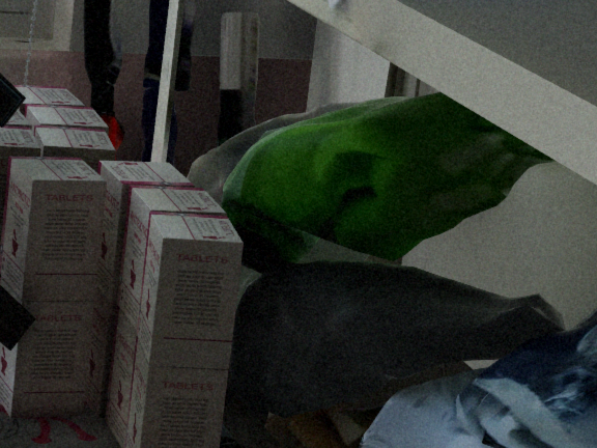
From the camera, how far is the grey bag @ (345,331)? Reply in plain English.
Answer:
The z-distance from the camera to the grey bag @ (345,331) is 1.82 metres.
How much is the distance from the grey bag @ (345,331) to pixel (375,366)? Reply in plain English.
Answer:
Measured point to point, the grey bag @ (345,331) and pixel (375,366) are 0.04 metres apart.
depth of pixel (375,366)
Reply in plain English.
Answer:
The camera sees pixel (375,366) at a depth of 1.80 metres.
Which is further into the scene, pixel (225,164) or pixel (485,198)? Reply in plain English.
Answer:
Of pixel (225,164) and pixel (485,198), the one with the larger depth is pixel (225,164).
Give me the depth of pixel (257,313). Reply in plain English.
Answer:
In camera coordinates, pixel (257,313) has a depth of 1.95 metres.
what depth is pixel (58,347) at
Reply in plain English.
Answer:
Measured from the camera, pixel (58,347) is 1.85 metres away.
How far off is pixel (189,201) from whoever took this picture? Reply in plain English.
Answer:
The distance between the lens and pixel (189,201) is 1.80 metres.
